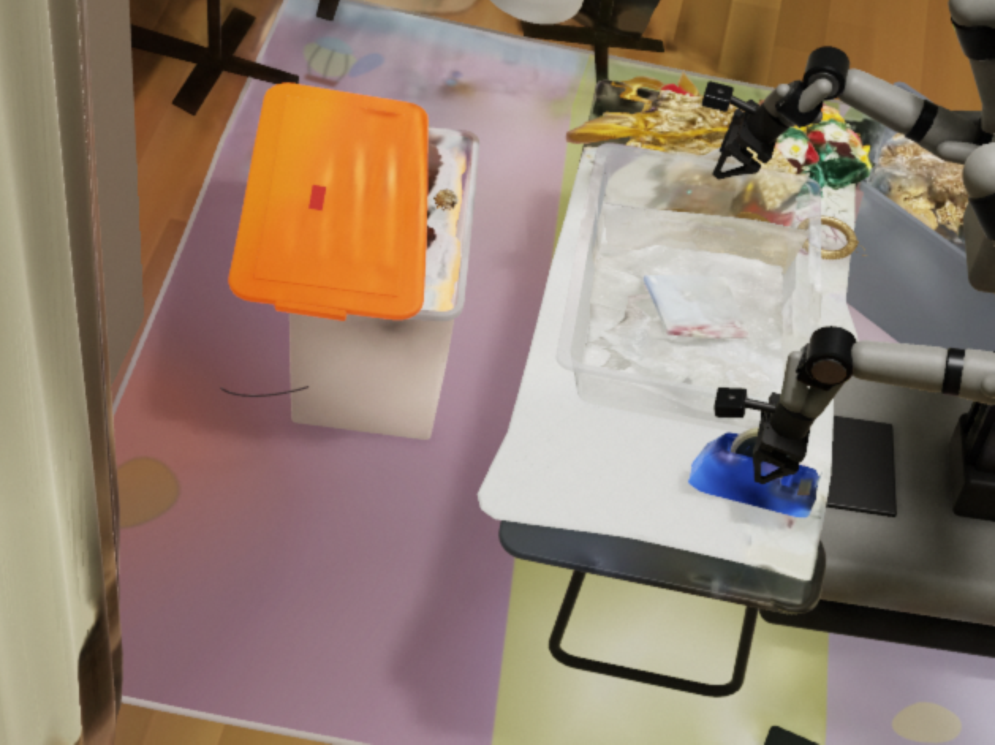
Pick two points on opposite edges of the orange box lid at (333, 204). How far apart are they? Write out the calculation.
True span ~ 31.6 cm
Edges: (245, 190), (426, 220)
Apparent span = sqrt((426 - 245)**2 + (220 - 190)**2) = 183 px
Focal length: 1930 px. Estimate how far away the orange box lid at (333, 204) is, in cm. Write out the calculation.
Depth = focal length * true span / apparent span = 1930 * 31.6 / 183 = 333.3 cm
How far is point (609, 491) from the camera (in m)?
2.837
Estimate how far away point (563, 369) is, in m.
2.997
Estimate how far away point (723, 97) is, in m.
2.988
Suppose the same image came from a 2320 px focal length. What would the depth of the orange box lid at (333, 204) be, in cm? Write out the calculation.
Depth = focal length * true span / apparent span = 2320 * 31.6 / 183 = 400.6 cm
